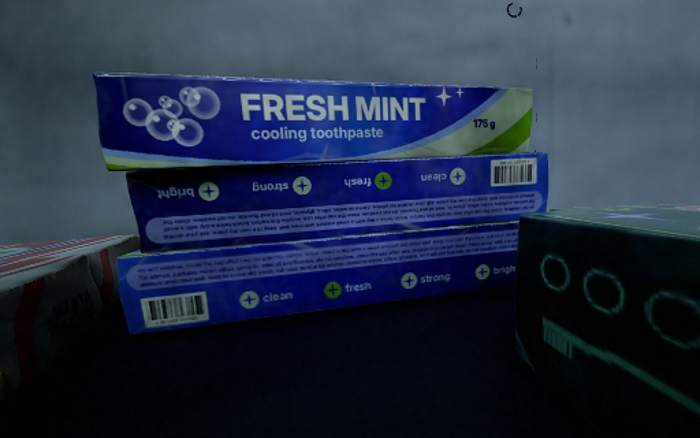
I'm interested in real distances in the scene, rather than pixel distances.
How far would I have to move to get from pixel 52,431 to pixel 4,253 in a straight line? ~12.7 centimetres
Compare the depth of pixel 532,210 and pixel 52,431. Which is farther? pixel 532,210
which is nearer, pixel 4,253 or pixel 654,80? pixel 4,253
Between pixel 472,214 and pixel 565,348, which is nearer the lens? pixel 565,348
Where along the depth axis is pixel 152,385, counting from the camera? ~9.0 centimetres
